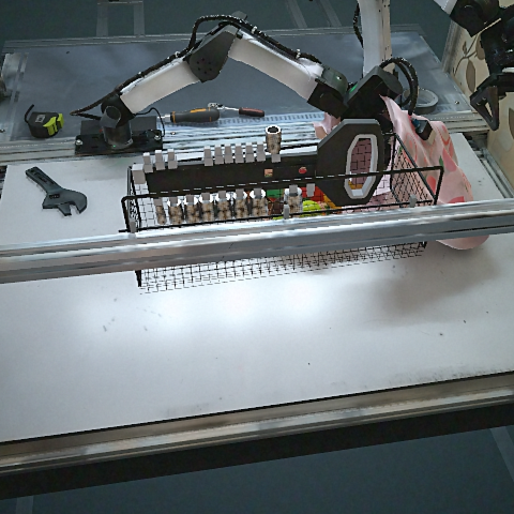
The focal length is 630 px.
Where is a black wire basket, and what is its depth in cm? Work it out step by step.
Location: (133, 221)
Edge pixels: (124, 196), (442, 166)
Apparent span = sqrt((442 - 124)^2 + (196 - 166)^2) = 319 px
Physical span: about 34.7 cm
Distance from the camera = focal length * physical span / apparent span = 630 * 34.7 / 319 = 68.5 cm
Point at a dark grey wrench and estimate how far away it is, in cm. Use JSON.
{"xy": [63, 202], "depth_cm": 131.0}
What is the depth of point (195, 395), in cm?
101.4
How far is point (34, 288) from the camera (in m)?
1.155
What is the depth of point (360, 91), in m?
1.221
